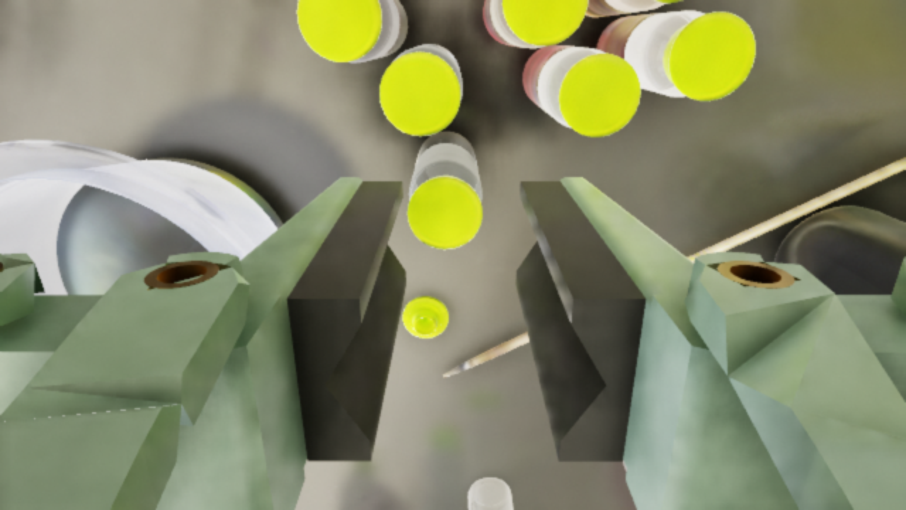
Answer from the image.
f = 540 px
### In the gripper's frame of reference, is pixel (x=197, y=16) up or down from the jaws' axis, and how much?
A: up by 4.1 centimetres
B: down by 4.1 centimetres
A: up by 4.1 centimetres

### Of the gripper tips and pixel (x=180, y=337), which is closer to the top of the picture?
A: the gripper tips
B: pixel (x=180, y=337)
A: the gripper tips

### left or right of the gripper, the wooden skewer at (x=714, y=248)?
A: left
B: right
B: right

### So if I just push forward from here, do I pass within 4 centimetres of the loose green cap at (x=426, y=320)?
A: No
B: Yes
A: No

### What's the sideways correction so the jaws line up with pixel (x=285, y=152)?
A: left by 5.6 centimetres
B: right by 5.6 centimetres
A: left by 5.6 centimetres

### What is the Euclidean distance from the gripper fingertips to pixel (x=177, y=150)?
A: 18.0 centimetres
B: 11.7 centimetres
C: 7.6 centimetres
B: 11.7 centimetres

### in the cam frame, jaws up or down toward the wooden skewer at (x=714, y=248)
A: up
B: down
B: down

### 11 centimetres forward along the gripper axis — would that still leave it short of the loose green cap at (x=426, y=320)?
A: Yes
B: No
B: No

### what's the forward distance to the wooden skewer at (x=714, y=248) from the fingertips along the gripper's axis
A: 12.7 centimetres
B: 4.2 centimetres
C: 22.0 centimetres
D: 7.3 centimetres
D: 7.3 centimetres

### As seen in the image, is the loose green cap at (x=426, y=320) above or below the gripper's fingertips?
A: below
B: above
A: below

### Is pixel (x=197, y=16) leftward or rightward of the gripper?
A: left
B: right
A: left

